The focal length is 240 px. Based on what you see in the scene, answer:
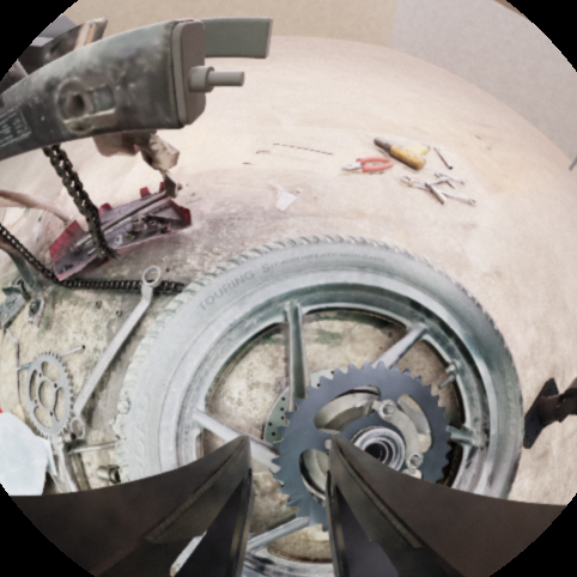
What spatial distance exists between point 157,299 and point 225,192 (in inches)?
12.52

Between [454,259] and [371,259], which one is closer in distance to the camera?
[371,259]

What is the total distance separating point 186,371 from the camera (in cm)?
27.2

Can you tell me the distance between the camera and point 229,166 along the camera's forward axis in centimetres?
62.8

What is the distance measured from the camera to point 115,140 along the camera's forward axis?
28.3 centimetres

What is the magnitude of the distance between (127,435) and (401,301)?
16.27 inches

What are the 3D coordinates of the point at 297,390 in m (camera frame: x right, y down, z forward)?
(0.011, 0.128, 0.286)

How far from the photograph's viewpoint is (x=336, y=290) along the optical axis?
1.139ft

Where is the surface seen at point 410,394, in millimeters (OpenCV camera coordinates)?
(125, 110, 214)

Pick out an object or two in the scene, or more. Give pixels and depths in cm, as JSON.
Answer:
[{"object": "black drive chain", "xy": [103, 285], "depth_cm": 43.2}, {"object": "silver ring spanner", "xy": [129, 322], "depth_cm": 38.9}, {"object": "black sprocket", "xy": [299, 433], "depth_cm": 19.8}, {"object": "grey sprocket", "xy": [49, 356], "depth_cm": 33.7}]

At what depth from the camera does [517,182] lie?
764 mm

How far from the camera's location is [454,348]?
1.016ft

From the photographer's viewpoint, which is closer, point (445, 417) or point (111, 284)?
point (445, 417)

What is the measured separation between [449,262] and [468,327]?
25.2 cm

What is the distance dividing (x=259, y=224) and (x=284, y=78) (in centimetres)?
136.3

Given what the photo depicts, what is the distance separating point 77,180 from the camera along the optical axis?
190mm

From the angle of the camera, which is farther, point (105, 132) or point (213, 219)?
point (213, 219)

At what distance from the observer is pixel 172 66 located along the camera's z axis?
0.064 meters
